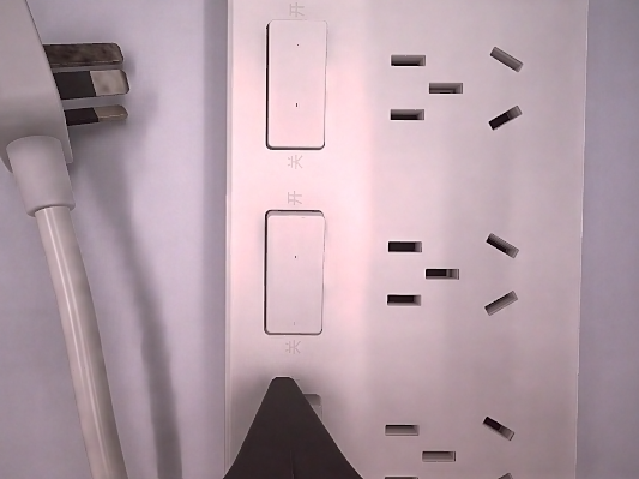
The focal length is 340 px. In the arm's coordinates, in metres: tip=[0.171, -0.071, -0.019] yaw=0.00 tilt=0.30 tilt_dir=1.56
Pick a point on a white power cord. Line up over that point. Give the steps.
White power cord: at (20, 113)
Going straight down, the gripper lands at: (282, 392)
Gap right in the image ≈ -0.057 m
Gap up in the image ≈ 0.064 m
Image right, in the arm's axes = (cos(yaw), sin(yaw)) = (cos(0.00), sin(0.00)) = (1.000, 0.000)
Image up, in the arm's axes = (-sin(yaw), cos(yaw)) = (0.000, 1.000)
Move = gap right · image right + gap up · image up = -0.057 · (1.000, 0.000) + 0.064 · (0.000, 1.000) = (-0.057, 0.064) m
Target = tip + move = (0.171, -0.071) + (-0.057, 0.064) = (0.114, -0.007) m
Length of the move = √((-0.057)² + 0.064²) = 0.086 m
Lined up before the move (within 0.02 m)? 0.086 ≥ 0.02, so no
